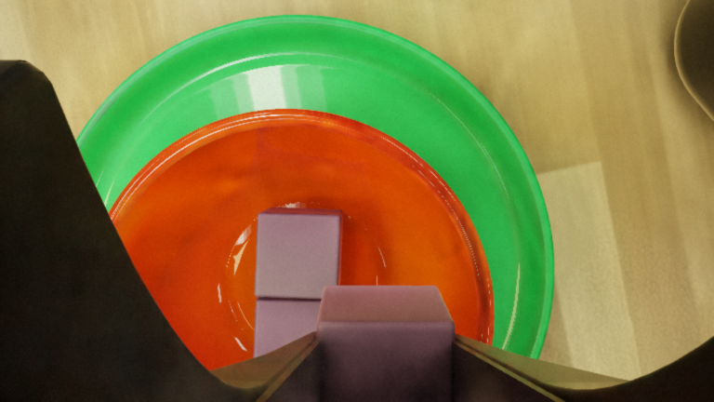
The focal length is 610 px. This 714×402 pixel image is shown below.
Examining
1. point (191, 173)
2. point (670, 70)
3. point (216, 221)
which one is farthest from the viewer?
point (670, 70)

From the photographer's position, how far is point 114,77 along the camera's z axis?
0.244 metres

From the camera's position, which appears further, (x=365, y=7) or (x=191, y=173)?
(x=365, y=7)

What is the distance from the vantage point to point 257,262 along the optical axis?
0.601 feet

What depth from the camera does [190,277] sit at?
7.86 inches

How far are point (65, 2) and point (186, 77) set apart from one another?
74mm

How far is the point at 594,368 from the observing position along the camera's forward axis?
0.814ft

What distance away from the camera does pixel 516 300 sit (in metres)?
0.215

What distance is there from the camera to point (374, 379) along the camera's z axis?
11.4 centimetres

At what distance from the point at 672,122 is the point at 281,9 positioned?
0.534 feet

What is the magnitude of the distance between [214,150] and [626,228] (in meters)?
0.169

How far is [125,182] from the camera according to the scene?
215mm

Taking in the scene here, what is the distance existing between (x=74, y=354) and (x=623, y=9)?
258 millimetres

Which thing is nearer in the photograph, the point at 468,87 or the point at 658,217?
the point at 468,87

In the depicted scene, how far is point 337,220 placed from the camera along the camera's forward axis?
18.2 centimetres

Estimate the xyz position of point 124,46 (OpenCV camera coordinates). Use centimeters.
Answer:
(-9.3, -6.2, 24.3)

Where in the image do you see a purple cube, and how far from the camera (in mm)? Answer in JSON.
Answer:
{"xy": [292, 246], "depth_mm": 183}

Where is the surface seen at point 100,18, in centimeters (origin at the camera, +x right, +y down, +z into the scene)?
(-10.3, -7.3, 24.2)
